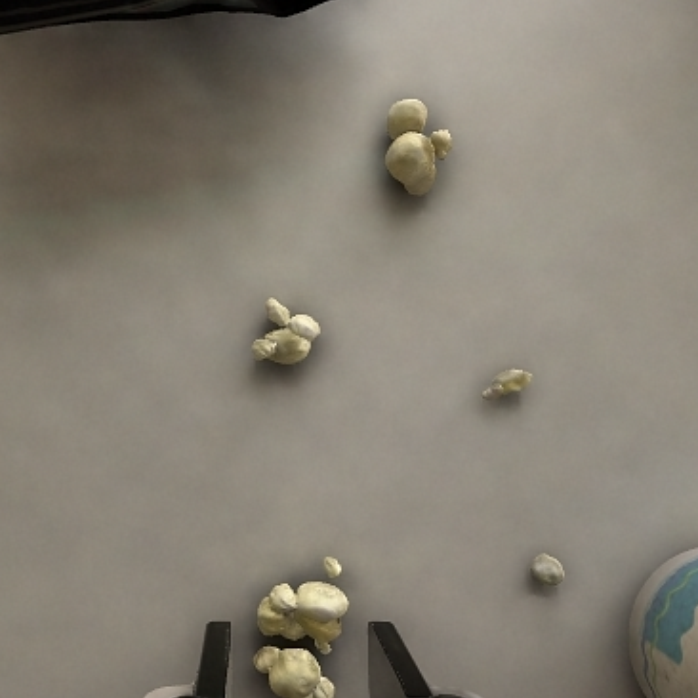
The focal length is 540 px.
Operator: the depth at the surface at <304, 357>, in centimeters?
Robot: 17.1 cm
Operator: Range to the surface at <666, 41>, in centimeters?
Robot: 20.5 cm
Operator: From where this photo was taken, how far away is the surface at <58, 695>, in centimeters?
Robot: 15.8 cm
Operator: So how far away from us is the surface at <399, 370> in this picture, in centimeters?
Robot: 18.3 cm
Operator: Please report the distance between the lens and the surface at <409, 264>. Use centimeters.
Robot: 18.5 cm
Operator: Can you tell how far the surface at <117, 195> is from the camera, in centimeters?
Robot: 16.6 cm
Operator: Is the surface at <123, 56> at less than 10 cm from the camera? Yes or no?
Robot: no
